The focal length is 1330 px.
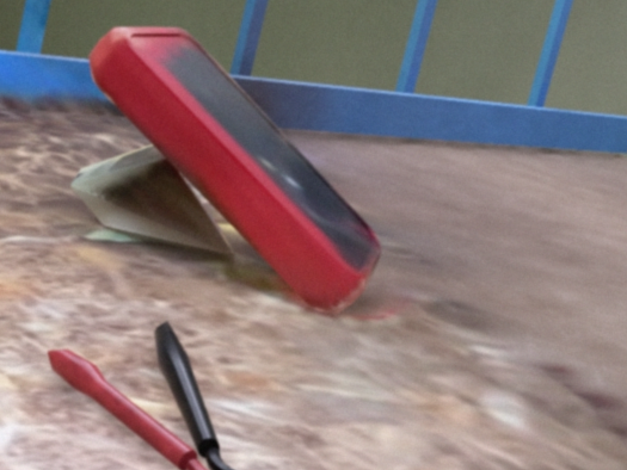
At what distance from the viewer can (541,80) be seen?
1.456 m

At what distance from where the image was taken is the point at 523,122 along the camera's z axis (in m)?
1.416

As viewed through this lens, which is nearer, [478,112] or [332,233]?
[332,233]

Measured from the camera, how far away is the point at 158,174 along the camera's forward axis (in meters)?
0.726

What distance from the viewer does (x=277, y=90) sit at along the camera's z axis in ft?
3.846

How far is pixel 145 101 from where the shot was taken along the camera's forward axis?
0.698m

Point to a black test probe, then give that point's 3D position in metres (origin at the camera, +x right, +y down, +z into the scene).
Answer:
[185, 378], at (-0.053, 0.060, 0.559)

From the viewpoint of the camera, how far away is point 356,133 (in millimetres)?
1256

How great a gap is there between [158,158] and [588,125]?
86.9cm

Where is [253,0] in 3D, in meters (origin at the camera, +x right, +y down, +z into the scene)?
(-0.052, -0.204, 1.150)

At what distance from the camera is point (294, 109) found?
3.915 ft

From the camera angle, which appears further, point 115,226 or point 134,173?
point 115,226

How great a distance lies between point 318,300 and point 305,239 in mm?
35

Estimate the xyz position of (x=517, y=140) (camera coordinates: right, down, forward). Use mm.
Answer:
(219, -102, 1420)

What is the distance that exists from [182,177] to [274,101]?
45.2 cm

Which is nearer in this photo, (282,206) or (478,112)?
(282,206)

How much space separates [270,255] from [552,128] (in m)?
0.803

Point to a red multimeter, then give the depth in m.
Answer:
(300, 206), 0.724 m

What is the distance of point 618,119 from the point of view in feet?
5.016
